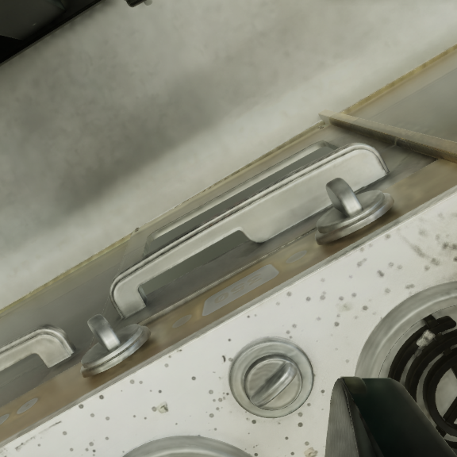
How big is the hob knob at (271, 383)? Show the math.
Physical size ~ 3.7 cm
Endpoints: (252, 403), (294, 361)
Apparent size = sqrt((294 - 252)**2 + (403 - 361)**2) = 59 px
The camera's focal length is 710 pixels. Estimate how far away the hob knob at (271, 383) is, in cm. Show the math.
Depth = focal length * physical size / apparent size = 710 * 3.7 / 59 = 44.5 cm
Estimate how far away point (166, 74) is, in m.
0.97
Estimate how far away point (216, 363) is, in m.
0.45
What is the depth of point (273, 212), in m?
0.56
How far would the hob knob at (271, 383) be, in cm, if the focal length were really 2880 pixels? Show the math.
Depth = focal length * physical size / apparent size = 2880 * 3.7 / 59 = 180.6 cm
